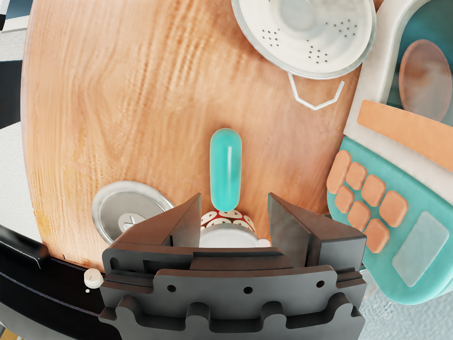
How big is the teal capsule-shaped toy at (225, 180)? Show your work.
Physical span ≈ 6.9 cm
Endpoints: (225, 128), (225, 212)
Apparent span = 212 - 128 = 84 px
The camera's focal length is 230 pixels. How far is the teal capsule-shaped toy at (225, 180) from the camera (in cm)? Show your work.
Distance from the camera = focal length × physical span / apparent span = 230 × 6.9 / 84 = 18.9 cm
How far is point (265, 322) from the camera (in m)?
0.048
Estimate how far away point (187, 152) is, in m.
0.191
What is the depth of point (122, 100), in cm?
16.9
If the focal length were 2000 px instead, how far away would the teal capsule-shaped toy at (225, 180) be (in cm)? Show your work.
Distance from the camera = focal length × physical span / apparent span = 2000 × 6.9 / 84 = 164.3 cm
